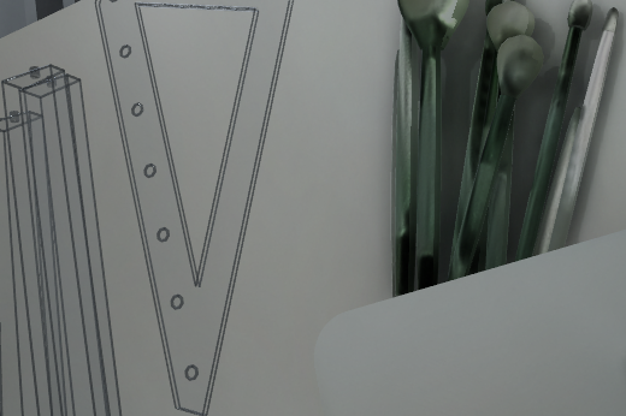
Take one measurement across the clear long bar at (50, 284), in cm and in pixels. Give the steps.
Actual size ≈ 3.9 cm
Edges: (24, 287), (92, 280)
Size in pixels = √((92 - 24)² + (287 - 280)²) = 68 px
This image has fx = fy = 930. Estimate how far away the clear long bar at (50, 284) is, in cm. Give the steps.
Distance = focal length × actual size / size in pixels = 930 × 3.9 / 68 = 53.3 cm
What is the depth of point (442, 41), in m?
0.47
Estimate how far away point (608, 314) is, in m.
0.32
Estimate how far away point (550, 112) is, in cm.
44.8
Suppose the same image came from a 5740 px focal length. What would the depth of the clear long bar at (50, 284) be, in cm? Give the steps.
Distance = focal length × actual size / size in pixels = 5740 × 3.9 / 68 = 329.2 cm
